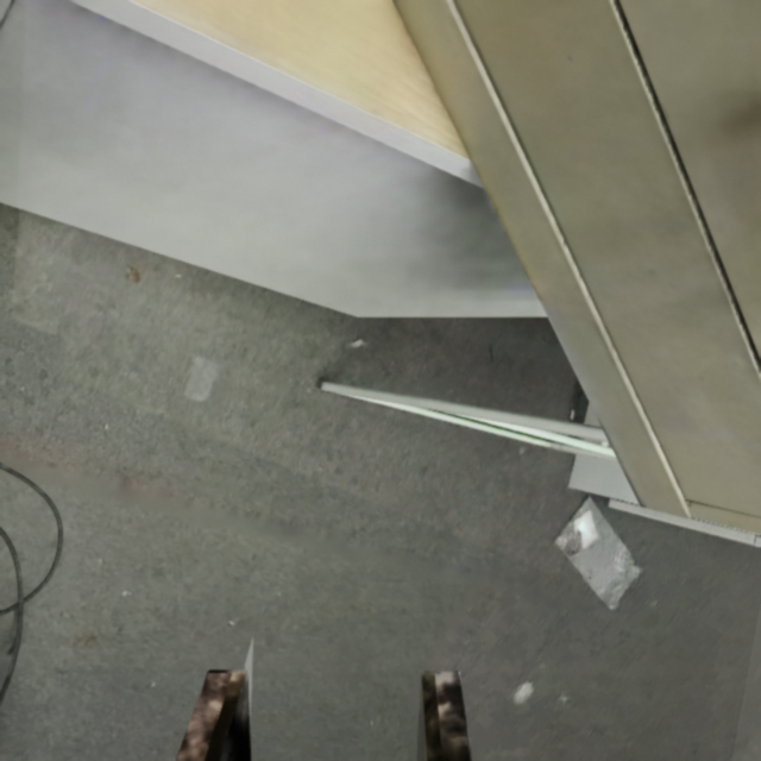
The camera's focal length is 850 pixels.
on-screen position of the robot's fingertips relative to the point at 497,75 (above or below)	Below.
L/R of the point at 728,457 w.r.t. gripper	Right.
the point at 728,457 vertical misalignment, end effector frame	5.2cm down.
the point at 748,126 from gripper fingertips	26.2cm.
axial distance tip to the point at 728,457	27.9cm.
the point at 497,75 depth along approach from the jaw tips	28.1cm.
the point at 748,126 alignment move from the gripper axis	14.5cm to the right, 11.0cm up.
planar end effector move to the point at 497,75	6.3cm to the right, 13.6cm up.
